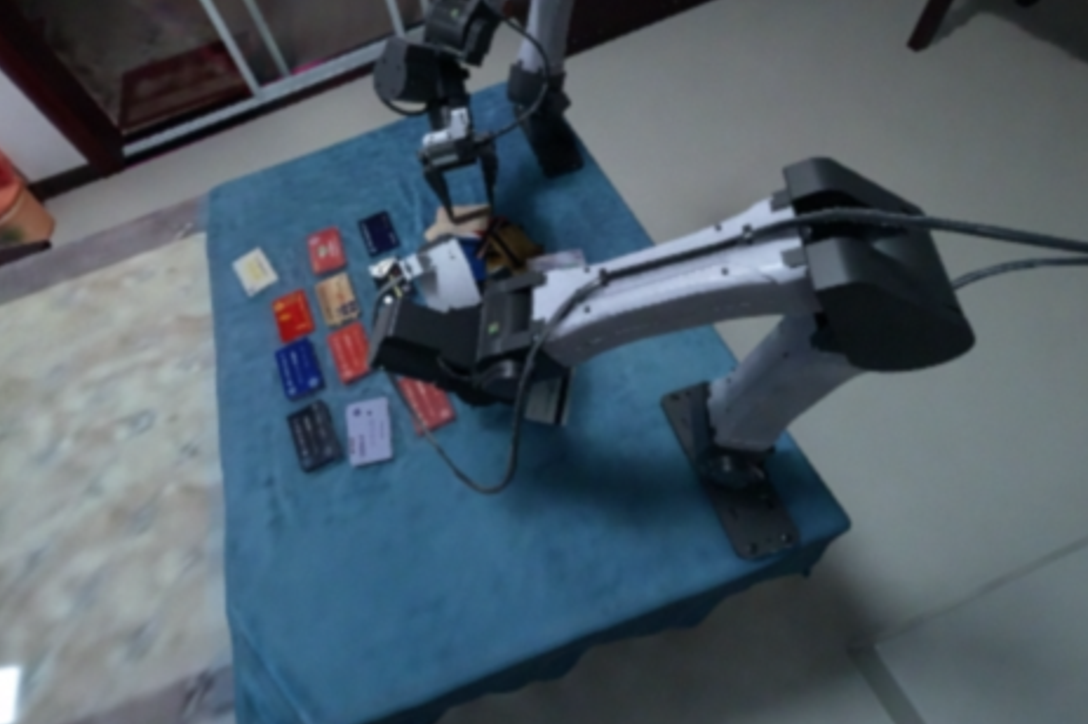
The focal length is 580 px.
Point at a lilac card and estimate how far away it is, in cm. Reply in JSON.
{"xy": [372, 445], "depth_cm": 76.6}
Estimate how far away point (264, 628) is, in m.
0.68
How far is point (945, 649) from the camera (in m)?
1.04
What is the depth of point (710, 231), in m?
0.37
